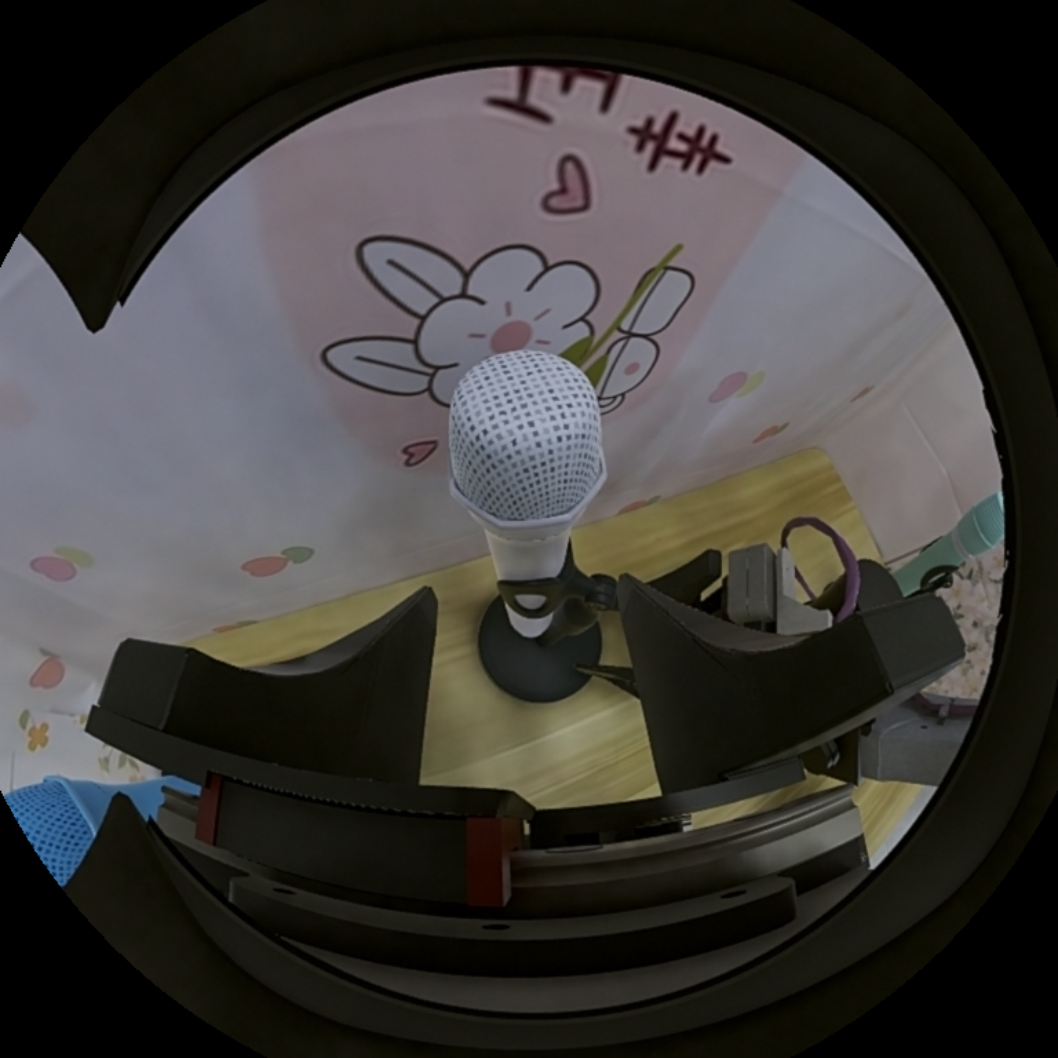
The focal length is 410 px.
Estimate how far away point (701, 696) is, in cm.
7.6
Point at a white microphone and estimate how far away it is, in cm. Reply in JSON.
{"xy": [517, 400], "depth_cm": 9.5}
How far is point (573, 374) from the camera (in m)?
0.101
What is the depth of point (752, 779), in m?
0.063
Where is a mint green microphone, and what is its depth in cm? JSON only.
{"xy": [969, 540], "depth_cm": 21.5}
